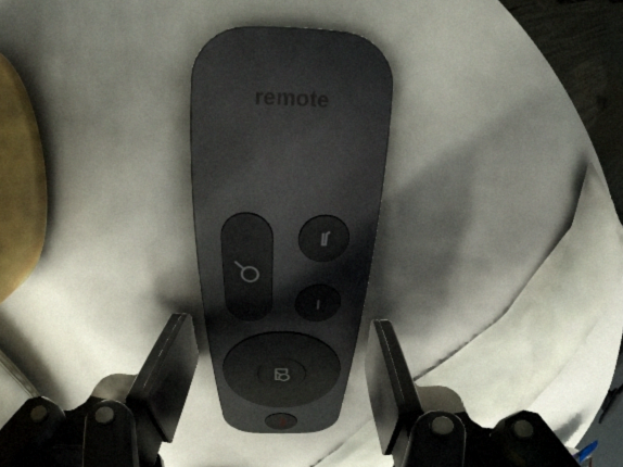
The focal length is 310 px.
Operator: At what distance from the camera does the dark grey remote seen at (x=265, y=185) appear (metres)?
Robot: 0.070 m.
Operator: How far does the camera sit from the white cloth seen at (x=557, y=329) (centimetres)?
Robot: 11.8 cm.
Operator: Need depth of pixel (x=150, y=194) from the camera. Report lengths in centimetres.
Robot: 7.6 cm.
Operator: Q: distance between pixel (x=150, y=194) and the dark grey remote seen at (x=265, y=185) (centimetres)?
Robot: 3.4 cm.
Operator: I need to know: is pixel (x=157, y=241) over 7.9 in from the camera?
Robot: No.
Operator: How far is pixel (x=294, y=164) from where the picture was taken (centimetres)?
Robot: 6.9 cm.
